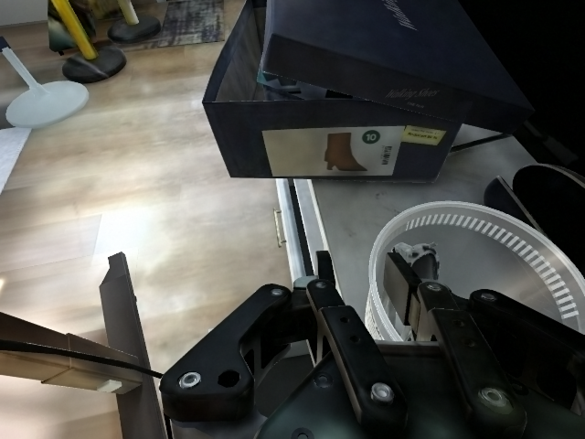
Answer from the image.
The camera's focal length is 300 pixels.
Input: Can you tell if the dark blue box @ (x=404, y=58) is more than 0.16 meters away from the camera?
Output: yes
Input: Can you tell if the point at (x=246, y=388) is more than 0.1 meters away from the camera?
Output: no
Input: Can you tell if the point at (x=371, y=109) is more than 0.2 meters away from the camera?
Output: yes
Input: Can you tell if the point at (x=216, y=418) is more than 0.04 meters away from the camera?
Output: yes
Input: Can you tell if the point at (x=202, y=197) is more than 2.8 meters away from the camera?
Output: no
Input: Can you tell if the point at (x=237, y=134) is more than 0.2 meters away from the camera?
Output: yes
